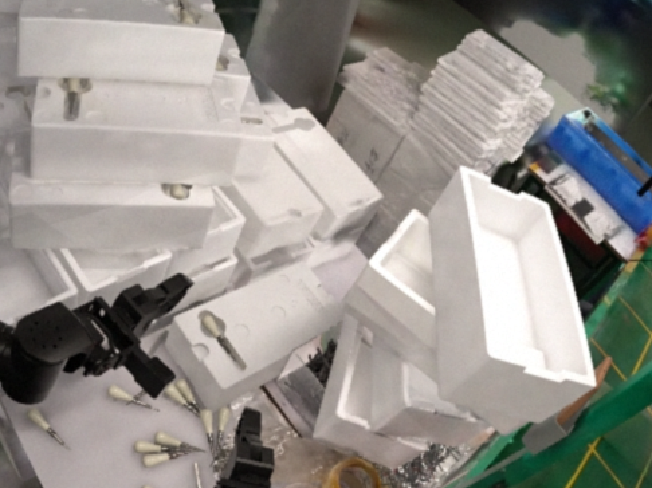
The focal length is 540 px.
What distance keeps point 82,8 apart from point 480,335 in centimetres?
72.3

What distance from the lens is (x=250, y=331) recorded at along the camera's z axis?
3.215ft

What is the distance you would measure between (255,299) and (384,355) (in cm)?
31.1

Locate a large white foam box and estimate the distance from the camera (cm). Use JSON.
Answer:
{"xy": [513, 358], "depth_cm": 54.9}

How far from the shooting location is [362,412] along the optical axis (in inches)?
35.73

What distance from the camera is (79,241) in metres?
0.795

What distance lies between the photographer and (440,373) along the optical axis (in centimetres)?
62.6

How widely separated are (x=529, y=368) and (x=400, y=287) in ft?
0.693

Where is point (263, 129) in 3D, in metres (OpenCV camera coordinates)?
(-0.119, -0.223, 1.020)

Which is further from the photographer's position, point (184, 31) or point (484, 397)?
point (184, 31)

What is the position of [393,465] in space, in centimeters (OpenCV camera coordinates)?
(12.3, 38.0, 86.7)

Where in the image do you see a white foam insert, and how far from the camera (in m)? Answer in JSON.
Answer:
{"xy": [299, 310], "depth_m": 1.058}

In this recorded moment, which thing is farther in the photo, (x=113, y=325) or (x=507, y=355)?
(x=113, y=325)

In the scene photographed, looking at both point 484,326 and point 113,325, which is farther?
point 113,325

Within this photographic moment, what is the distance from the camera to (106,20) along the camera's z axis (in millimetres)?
705

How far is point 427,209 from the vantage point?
81.65 inches

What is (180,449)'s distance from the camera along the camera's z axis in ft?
2.881

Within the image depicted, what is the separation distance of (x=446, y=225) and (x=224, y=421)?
1.744 ft

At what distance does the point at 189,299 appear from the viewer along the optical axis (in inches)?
41.22
